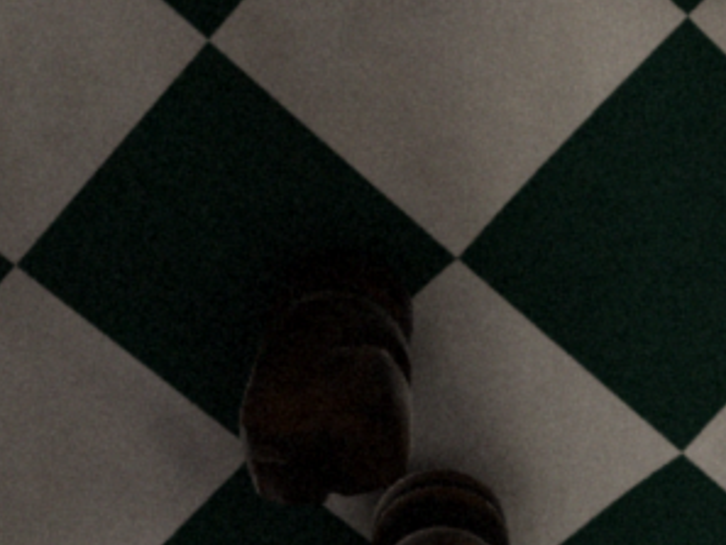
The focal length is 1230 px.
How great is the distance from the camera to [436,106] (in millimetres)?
138

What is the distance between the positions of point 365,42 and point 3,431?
6.7cm

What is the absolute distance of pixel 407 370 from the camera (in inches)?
5.08

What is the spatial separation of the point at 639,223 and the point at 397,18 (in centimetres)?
3.7

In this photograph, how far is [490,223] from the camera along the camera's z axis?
0.14 meters

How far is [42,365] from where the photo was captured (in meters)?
0.15

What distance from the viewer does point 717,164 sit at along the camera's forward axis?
140 mm

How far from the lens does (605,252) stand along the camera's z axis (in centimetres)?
14.3

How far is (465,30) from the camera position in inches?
5.34

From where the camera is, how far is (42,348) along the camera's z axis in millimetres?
152

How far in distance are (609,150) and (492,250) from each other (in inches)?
0.69

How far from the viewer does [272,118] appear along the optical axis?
13.8 centimetres

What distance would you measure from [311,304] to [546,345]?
3.2 cm

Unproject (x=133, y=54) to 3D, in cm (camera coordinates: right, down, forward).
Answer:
(-2.5, -2.4, 13.7)

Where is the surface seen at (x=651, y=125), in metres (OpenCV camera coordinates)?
(0.033, -0.017, 0.139)

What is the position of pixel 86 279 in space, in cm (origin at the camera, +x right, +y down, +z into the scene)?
(-3.3, 0.1, 14.8)

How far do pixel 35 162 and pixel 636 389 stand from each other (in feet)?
0.25
